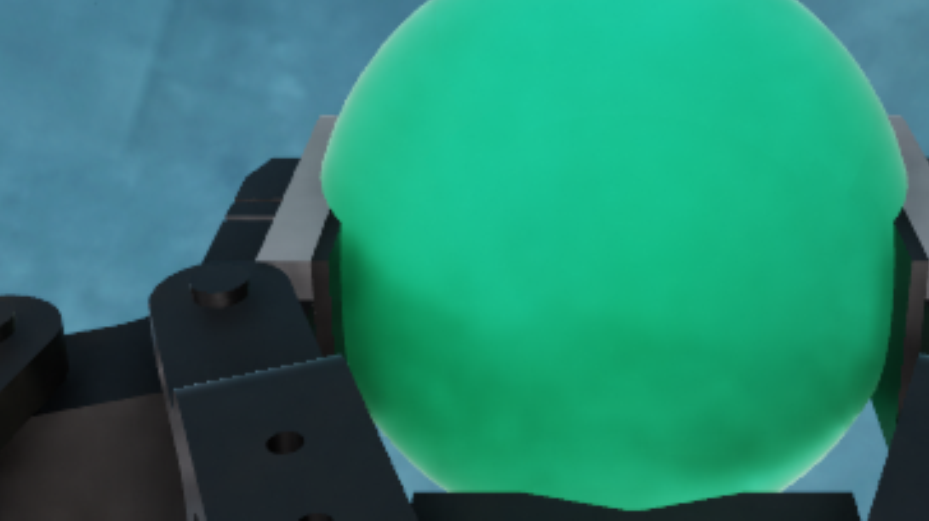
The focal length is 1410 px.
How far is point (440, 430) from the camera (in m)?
0.13
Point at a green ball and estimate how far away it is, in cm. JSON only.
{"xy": [572, 146], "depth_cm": 12.3}
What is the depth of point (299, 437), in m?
0.09
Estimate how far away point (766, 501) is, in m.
0.10
